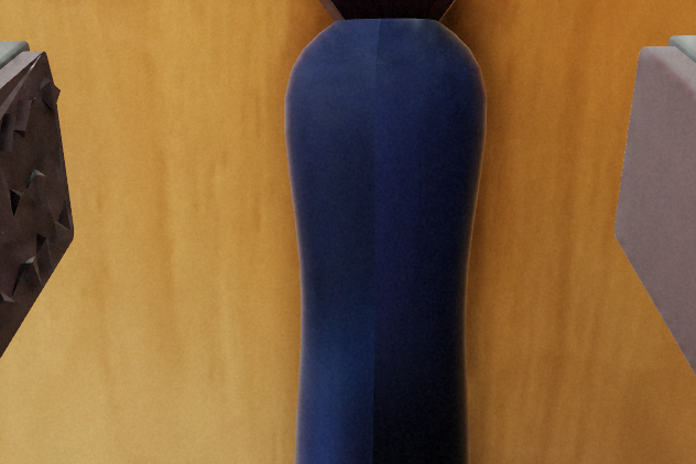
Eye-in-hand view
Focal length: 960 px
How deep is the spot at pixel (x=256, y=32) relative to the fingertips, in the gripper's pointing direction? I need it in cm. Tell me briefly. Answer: Roughly 8.7 cm ahead of the tips.
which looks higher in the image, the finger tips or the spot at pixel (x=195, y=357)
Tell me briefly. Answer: In the image, the finger tips appear higher than the spot at pixel (x=195, y=357).
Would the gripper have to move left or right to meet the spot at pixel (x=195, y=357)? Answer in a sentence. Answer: I'd say left.
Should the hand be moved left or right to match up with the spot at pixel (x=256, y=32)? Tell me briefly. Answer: Left!
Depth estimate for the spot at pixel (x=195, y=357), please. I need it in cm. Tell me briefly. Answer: 19.9 cm.
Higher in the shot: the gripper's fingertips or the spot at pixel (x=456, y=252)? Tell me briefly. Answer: In the shot, the gripper's fingertips appear higher than the spot at pixel (x=456, y=252).
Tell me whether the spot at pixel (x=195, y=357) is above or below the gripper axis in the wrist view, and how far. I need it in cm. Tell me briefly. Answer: 7.2 cm down in the wrist view.
